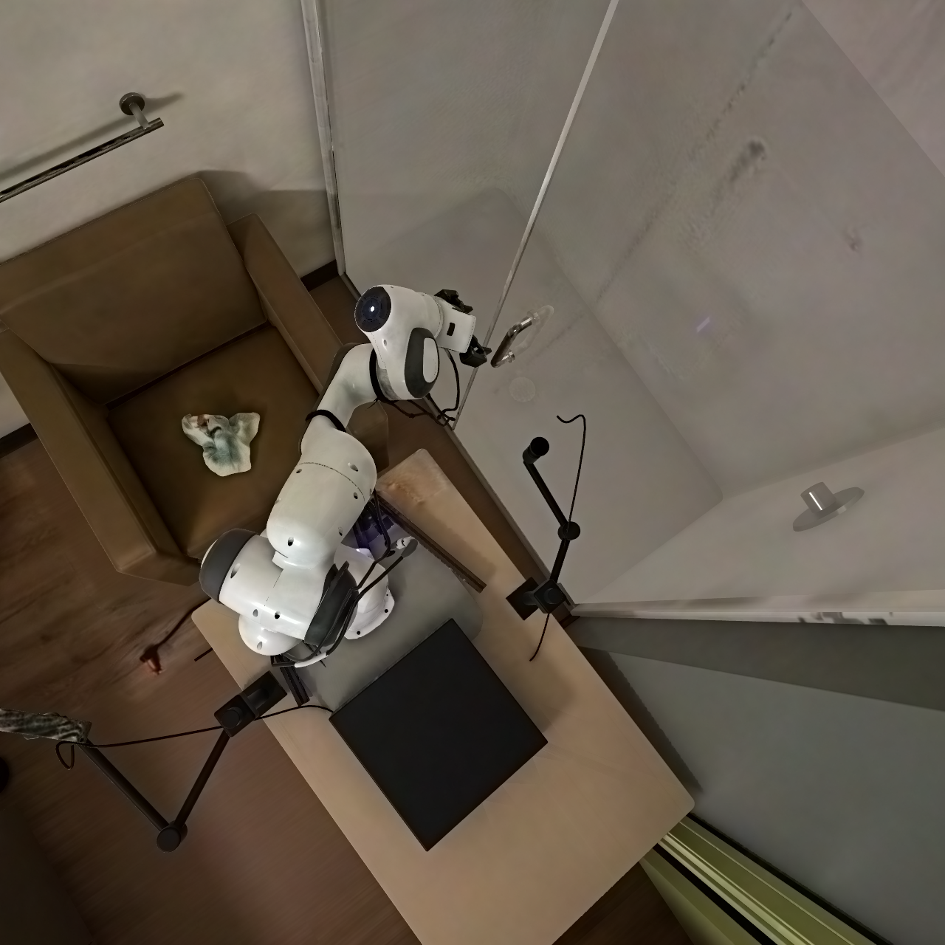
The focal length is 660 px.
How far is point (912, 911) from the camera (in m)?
0.99
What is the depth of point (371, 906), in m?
2.14
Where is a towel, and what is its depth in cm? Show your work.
Location: (219, 434)
Edges: (220, 415), (222, 476)
Span in the image = √((222 - 220)² + (476 - 415)²) = 61 px
Real span ≈ 17.3 cm
Depth = focal length × real span / span in the image = 660 × 17.3 / 61 = 187.2 cm
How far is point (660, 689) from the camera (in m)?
1.47
